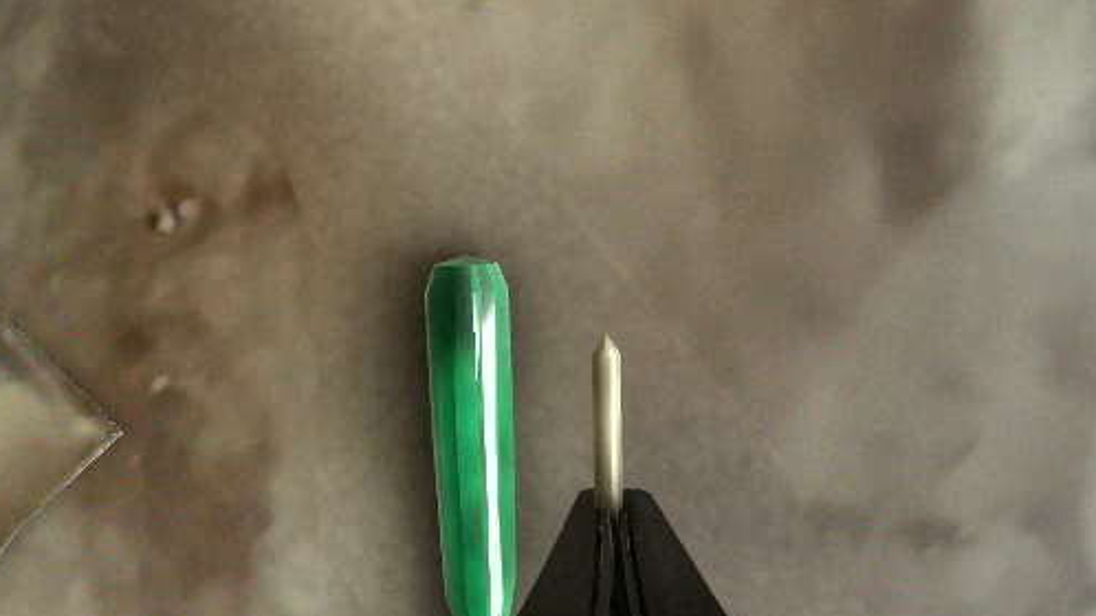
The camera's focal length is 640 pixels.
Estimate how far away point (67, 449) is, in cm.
15.6
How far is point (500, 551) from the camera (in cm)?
13.9
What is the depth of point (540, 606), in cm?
6.3
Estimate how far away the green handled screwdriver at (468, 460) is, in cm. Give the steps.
True size ≈ 1.7 cm
Opposite edges: (435, 462), (514, 458)
Apparent size = √((514 - 435)² + (462 - 458)²) = 79 px
Distance from the camera = focal length × true size / apparent size = 640 × 1.7 / 79 = 13.8 cm
